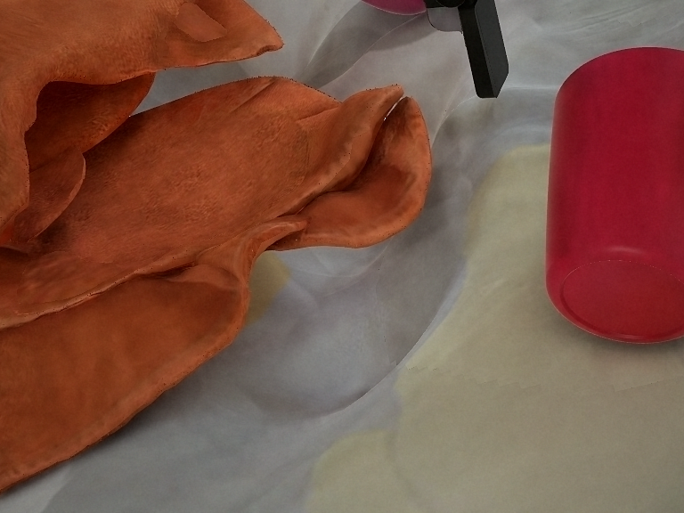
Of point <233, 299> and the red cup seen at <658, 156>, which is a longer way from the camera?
point <233, 299>
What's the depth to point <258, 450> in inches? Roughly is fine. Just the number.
20
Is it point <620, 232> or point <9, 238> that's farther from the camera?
point <9, 238>
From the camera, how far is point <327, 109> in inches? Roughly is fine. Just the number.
25
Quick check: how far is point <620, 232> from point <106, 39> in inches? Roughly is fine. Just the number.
12
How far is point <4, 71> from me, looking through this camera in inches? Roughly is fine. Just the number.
24
